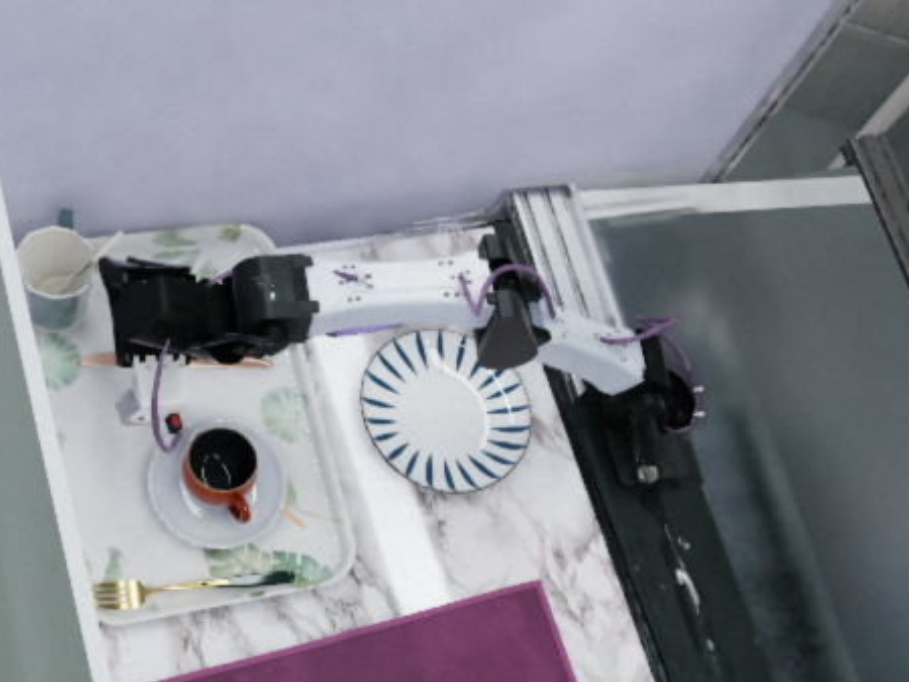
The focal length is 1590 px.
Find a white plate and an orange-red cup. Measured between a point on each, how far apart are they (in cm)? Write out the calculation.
White plate: pixel (423, 384), depth ~ 186.3 cm
Orange-red cup: pixel (217, 461), depth ~ 174.4 cm
Gap in the image plane ~ 23.9 cm
Depth gap = 186.3 - 174.4 = 11.9 cm
Total distance = sqrt(gap in the image plane**2 + depth gap**2) = sqrt(23.9**2 + 11.9**2) = 26.7 cm
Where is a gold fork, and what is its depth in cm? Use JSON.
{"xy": [251, 580], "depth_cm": 171.7}
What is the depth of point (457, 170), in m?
1.906
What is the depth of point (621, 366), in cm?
174.0
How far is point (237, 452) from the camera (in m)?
1.742
